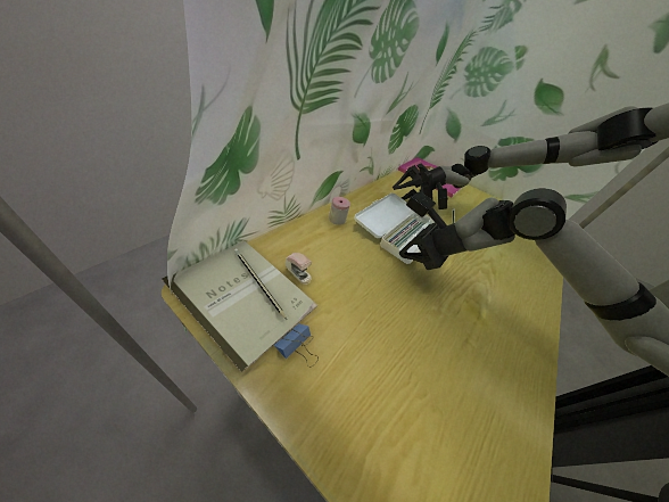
Estimate depth: the pale grey-green notebook at column 219, row 294. (Unit: centimeters) Digits only.
40.1

Estimate depth: the spot at pixel column 3, row 231. (Unit: centimeters) Digits only.
25.7

Estimate depth: the blue binder clip at column 286, row 347. (Unit: centimeters) Digits only.
34.4

Estimate depth: the spot at pixel column 429, row 365. (Unit: centimeters) Digits only.
38.4

Estimate depth: the spot at pixel column 92, row 344. (Unit: centimeters) Digits only.
96.8

